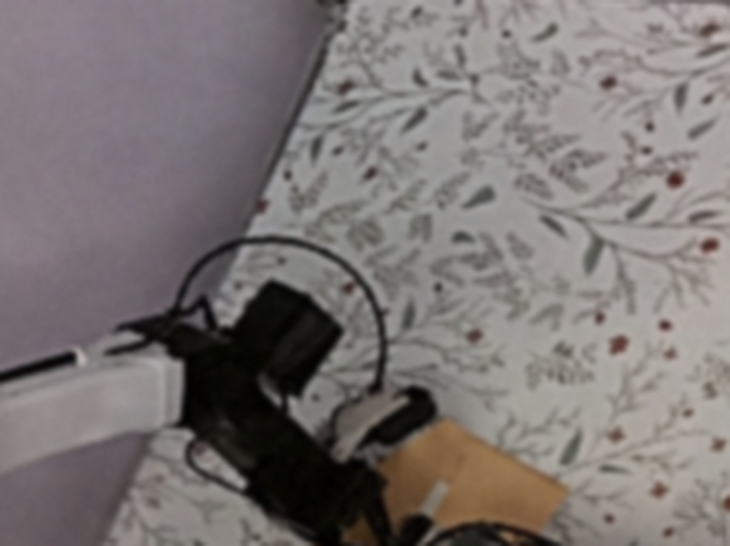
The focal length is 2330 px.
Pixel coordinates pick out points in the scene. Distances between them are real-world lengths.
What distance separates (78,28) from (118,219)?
0.552 ft

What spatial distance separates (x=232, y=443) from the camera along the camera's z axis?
1.665 m

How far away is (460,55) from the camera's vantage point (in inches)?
79.74

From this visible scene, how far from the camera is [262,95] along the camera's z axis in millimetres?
2114

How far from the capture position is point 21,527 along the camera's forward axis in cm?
190.9

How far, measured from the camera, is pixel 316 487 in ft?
5.568

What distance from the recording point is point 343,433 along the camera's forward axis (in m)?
1.727

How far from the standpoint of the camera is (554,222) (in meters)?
1.879

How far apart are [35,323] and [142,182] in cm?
16.8

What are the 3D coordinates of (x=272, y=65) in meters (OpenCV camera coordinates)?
(-0.084, -0.189, 2.122)

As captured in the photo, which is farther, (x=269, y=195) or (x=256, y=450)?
(x=269, y=195)

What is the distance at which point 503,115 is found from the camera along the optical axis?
1.965 meters

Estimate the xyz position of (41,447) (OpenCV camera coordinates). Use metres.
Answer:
(-0.210, 0.113, 1.520)

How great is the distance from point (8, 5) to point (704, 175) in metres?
0.565

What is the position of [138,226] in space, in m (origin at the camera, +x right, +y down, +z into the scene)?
(-0.192, -0.040, 1.992)

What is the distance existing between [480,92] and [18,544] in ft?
1.778

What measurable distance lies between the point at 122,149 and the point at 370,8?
287mm

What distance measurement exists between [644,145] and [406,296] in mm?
230

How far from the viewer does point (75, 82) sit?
1.910m
